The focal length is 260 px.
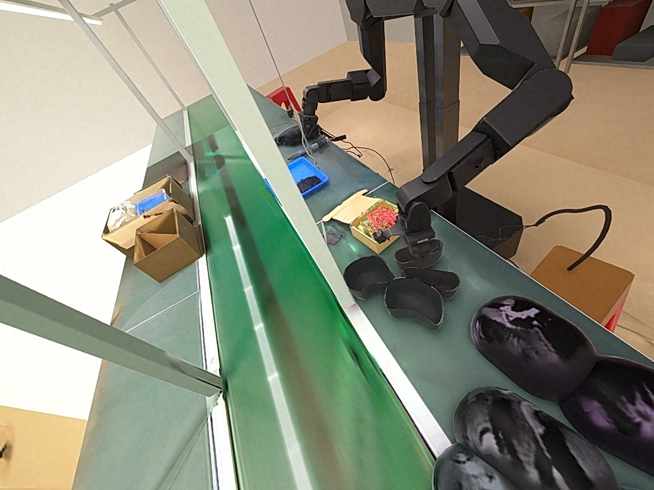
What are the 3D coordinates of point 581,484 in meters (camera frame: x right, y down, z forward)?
(0.343, 0.323, 0.346)

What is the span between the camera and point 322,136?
157.1 centimetres

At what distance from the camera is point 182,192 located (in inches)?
60.19

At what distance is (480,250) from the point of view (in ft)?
2.42

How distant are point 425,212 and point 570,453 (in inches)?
17.38

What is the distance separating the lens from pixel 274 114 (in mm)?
2140

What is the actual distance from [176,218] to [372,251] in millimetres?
911

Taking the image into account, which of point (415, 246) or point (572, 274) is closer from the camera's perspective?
point (415, 246)

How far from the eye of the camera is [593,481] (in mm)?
346

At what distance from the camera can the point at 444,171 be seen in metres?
0.53

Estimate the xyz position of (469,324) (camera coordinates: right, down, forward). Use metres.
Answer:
(0.341, 0.192, 0.619)

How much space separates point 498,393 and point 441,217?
0.55m

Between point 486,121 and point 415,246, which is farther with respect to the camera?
point 415,246

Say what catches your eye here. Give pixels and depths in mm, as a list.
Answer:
- black domed cover (514, 454): 383 mm
- small cardboard box (156, 244): 1241 mm
- black open housing (414, 291): 708 mm
- beige cardboard panel (358, 204): 998 mm

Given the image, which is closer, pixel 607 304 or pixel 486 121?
pixel 486 121

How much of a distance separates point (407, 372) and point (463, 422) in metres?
0.15

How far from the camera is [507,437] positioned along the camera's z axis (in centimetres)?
39.7

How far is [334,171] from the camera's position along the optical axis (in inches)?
49.81
